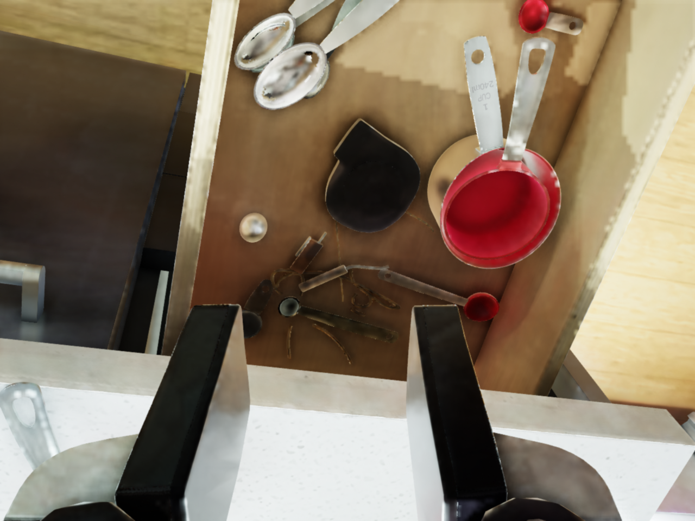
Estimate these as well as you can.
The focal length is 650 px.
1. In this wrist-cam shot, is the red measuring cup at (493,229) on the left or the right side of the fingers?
Right.
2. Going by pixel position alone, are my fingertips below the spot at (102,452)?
No.
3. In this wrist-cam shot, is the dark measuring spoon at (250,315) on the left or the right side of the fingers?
Left.
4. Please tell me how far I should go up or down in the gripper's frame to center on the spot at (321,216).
Down 13.6 cm.
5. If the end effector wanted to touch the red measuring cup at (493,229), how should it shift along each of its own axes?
Right 11.2 cm; down 15.1 cm; forward 34.7 cm.
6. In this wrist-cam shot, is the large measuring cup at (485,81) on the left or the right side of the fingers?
Right.
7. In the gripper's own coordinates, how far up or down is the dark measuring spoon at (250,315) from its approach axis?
Down 21.4 cm.
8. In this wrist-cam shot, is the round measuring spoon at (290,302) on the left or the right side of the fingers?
Left.
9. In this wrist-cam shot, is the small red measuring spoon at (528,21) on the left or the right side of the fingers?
Right.
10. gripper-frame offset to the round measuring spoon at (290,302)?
Left 4.0 cm; down 20.6 cm; forward 33.2 cm.
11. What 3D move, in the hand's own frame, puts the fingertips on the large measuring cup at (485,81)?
Right 8.8 cm; down 3.5 cm; forward 31.4 cm.
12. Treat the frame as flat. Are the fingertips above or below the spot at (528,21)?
Below.
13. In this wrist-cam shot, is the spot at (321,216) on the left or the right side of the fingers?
Left.
